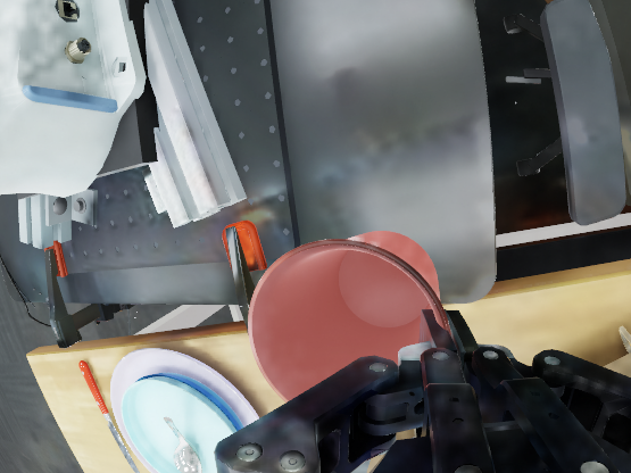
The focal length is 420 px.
The z-distance from the camera to the point at 387,297 is 0.229 m.
For the point at 46,17 versus the point at 190,398, closer to the camera is the point at 46,17.
Of the point at 424,455 and the point at 160,357, the camera is farther from the point at 160,357.
Along the camera's viewing axis, the point at 548,421 is 0.075 m out.
Seen from the camera, the point at 54,169 lies at a depth of 0.252 m.
The actual distance between the point at 160,357 and the point at 190,398 is close to 0.060 m.
